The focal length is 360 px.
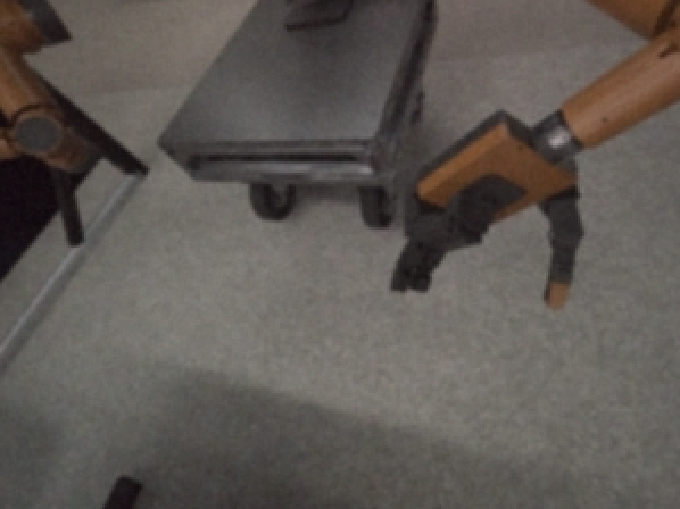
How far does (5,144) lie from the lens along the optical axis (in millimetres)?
738

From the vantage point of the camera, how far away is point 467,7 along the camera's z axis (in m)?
1.41

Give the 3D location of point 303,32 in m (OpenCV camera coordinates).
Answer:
(-0.073, -0.561, 0.898)

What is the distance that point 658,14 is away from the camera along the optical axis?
262mm

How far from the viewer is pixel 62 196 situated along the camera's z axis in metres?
1.35

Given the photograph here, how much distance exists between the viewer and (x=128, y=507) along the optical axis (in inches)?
34.99

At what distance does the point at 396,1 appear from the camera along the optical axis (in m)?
0.83

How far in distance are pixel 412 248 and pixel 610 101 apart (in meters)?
0.28

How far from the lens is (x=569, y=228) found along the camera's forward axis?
1.188ft

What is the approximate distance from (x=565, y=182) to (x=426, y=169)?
147 mm

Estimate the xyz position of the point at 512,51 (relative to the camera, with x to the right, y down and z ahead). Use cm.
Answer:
(64.1, -73.6, 119.3)

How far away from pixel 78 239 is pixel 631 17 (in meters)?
1.64

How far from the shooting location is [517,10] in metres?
1.29

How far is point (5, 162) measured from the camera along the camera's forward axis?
1464 mm

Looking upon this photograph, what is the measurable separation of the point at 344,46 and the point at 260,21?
0.36m

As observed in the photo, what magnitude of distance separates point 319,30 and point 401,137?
0.37 m

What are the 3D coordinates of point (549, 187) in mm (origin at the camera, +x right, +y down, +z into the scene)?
(231, -73, 359)

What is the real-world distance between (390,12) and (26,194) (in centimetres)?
151.6
